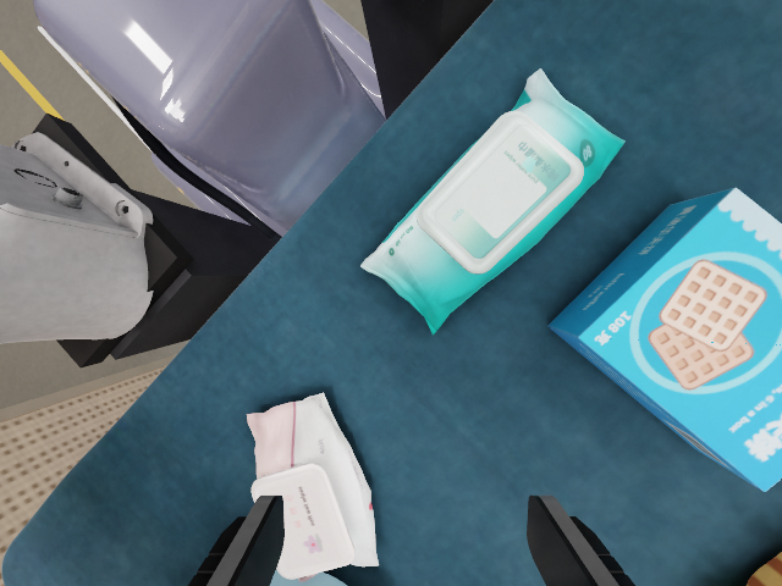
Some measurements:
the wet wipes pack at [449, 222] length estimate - 19.8 cm.
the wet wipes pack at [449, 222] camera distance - 17.7 cm.
